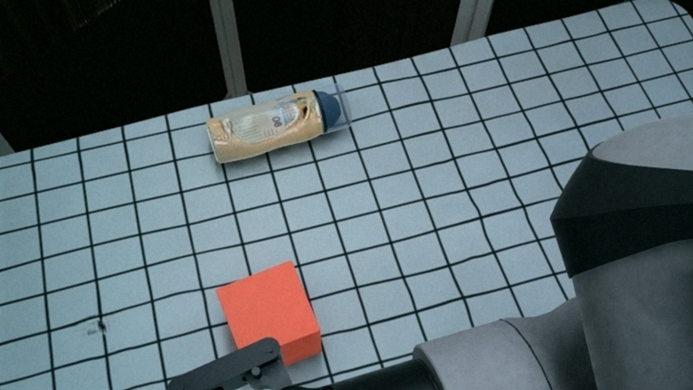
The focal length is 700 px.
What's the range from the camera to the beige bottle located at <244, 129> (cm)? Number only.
67.5
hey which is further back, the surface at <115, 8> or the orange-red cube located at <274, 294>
surface at <115, 8>
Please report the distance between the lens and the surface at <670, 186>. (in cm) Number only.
22.4
